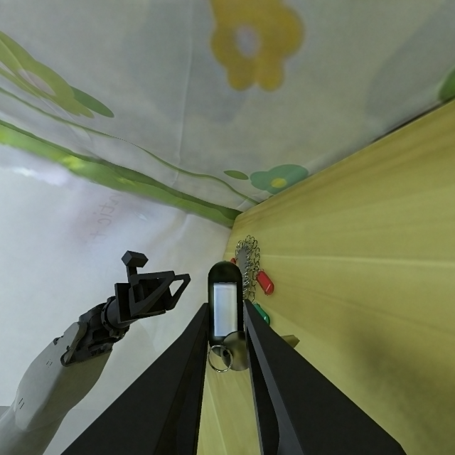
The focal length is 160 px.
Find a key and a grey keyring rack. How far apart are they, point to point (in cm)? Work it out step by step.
Key: pixel (228, 344), depth ≈ 10.2 cm
Grey keyring rack: pixel (245, 254), depth ≈ 41.6 cm
Gap across the image ≈ 4.6 cm
Depth gap = 41.6 - 10.2 = 31.4 cm
Distance = √(gap across the image² + depth gap²) = √(4.6² + 31.4²) = 31.7 cm
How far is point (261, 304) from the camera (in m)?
0.291
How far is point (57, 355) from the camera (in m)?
0.291
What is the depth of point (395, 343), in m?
0.123
